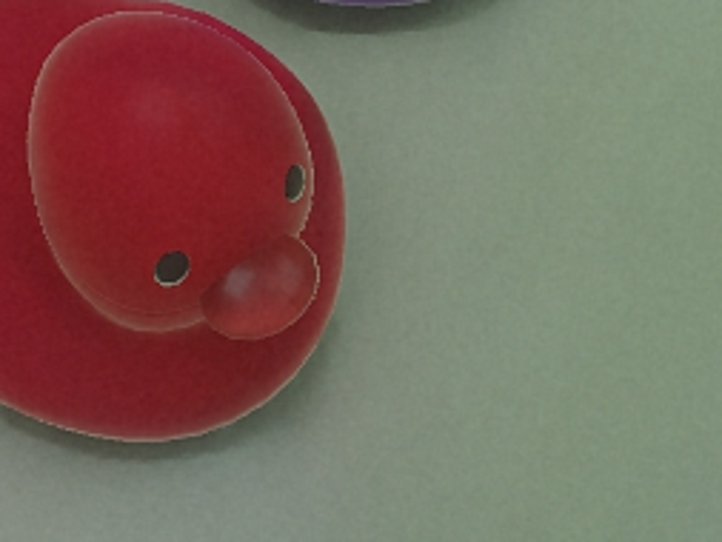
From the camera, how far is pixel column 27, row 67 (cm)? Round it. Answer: About 17cm.
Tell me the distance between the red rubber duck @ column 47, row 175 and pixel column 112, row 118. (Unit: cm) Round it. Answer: About 1cm.
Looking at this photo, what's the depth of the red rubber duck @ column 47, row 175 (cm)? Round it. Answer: About 15cm.
